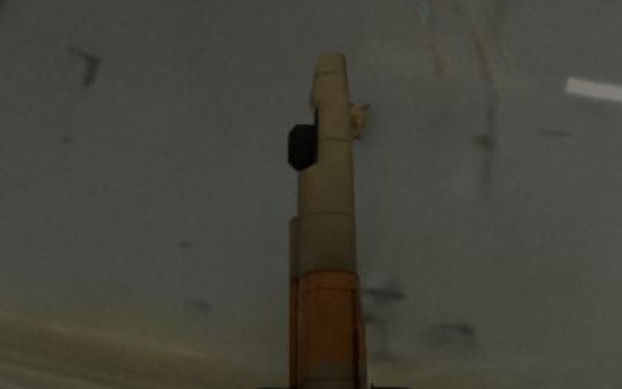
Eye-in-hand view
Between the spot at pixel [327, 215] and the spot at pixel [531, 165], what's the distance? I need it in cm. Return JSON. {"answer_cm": 13.5}
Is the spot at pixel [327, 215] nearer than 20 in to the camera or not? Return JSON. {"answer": true}
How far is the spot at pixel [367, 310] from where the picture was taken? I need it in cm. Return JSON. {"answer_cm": 26.0}
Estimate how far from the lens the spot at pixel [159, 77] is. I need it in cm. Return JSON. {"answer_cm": 30.1}
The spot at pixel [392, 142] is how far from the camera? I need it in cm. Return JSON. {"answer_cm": 29.4}
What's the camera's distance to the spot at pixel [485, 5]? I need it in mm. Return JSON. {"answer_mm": 333}
